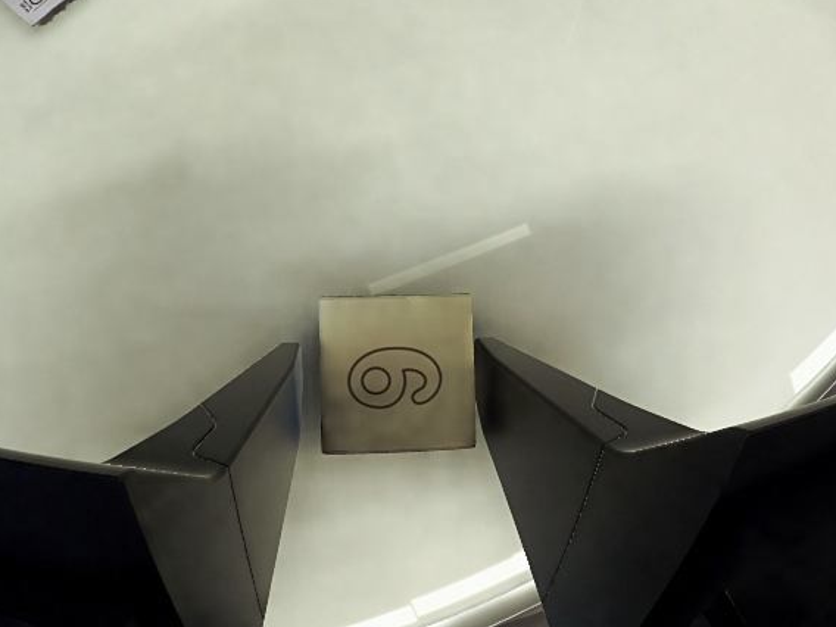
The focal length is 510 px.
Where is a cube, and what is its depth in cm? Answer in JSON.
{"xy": [402, 343], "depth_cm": 9.4}
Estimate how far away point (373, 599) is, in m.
0.108
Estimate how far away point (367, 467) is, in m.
0.117
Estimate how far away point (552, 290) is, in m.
0.127
